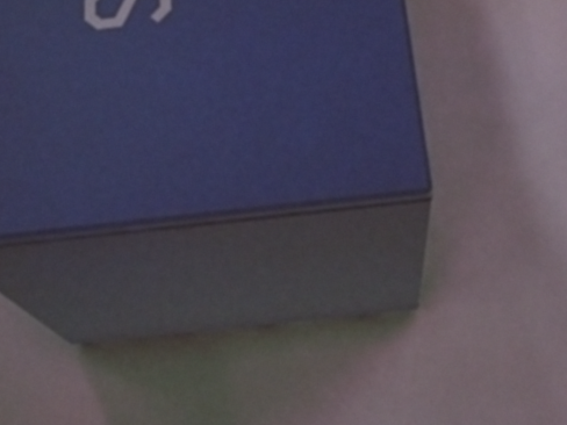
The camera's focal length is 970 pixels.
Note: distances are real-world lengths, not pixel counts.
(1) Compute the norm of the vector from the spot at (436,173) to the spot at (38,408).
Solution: It comes to 11.2 cm.
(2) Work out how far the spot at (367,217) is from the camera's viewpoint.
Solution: Around 16.7 cm.
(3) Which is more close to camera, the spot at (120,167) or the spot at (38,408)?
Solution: The spot at (120,167) is closest.
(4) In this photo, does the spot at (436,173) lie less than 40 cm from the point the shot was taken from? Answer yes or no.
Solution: yes
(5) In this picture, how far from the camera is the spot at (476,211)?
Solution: 23.8 cm, roughly.
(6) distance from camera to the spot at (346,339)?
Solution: Roughly 23.0 cm.
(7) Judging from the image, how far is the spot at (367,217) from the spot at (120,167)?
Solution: It comes to 4.3 cm.
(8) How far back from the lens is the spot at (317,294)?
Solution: About 20.9 cm from the camera.
